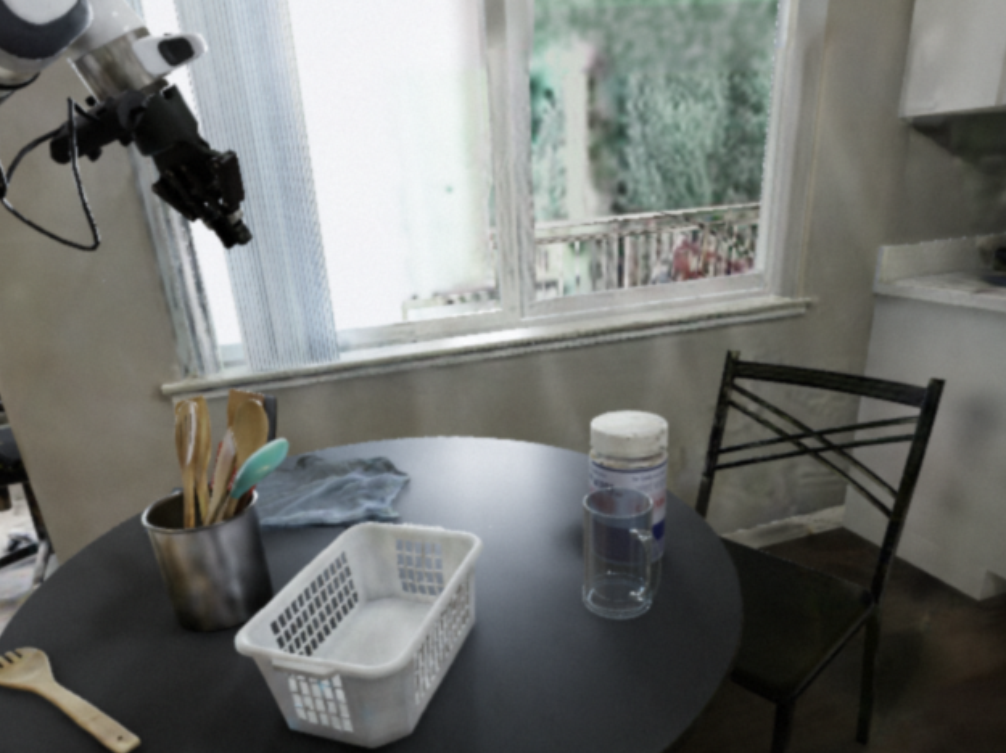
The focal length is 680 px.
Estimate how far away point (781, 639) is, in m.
1.265
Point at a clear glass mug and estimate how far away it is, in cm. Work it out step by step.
Pixel: (631, 570)
Edge pixels: (622, 487), (622, 619)
Apparent size = 619 − 487 = 132 px
Actual size ≈ 17.1 cm
Distance = focal length × actual size / apparent size = 680 × 17.1 / 132 = 88.1 cm
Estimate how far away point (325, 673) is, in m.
0.643
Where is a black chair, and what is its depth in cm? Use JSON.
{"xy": [795, 608], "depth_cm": 134.7}
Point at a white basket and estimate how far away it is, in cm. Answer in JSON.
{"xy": [395, 633], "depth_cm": 87.6}
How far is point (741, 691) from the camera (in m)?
1.788
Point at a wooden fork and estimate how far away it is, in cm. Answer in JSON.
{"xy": [21, 671], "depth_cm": 84.5}
